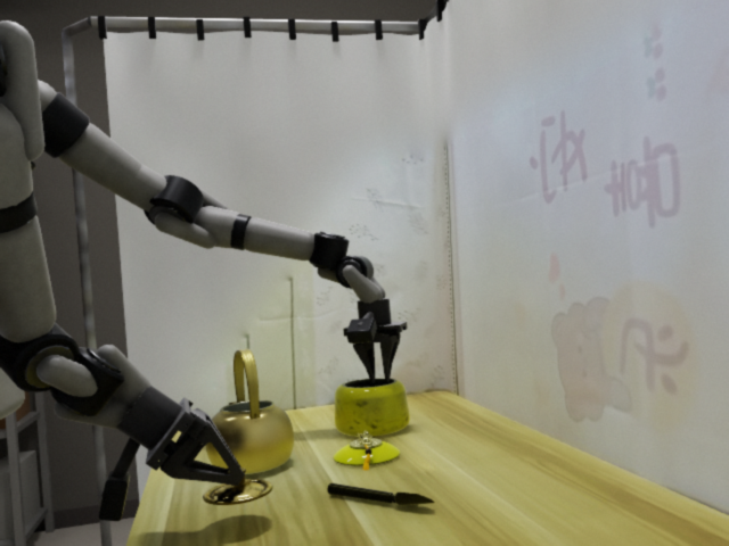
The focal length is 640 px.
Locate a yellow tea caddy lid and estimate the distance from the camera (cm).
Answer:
(386, 452), 93.5 cm

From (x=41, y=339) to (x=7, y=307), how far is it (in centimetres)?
4.8

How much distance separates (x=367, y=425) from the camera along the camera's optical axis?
106.9 centimetres

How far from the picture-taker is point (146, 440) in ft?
2.247

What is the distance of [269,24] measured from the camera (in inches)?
54.07

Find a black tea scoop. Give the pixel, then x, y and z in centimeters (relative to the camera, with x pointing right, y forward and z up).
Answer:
(359, 491), at (-0.6, 77.4, -26.4)

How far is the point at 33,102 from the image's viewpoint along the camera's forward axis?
523mm

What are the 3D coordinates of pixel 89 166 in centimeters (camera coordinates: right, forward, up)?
(-44.4, 103.8, 17.2)

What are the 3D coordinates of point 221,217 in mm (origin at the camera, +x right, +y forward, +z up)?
(-251, 1130, 97)

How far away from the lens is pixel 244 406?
0.997 metres

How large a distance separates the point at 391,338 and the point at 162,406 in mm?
486

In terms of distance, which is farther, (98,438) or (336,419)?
(98,438)

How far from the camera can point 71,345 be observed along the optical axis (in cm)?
62.7

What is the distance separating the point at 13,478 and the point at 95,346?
4.722ft

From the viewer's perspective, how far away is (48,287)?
0.591 metres

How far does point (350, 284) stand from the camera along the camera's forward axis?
111.2 cm

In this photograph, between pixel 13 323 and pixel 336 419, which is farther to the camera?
pixel 336 419

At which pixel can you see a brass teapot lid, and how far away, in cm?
[236,496], 70.6 cm

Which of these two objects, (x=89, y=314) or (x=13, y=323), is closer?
(x=13, y=323)

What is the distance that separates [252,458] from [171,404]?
237mm
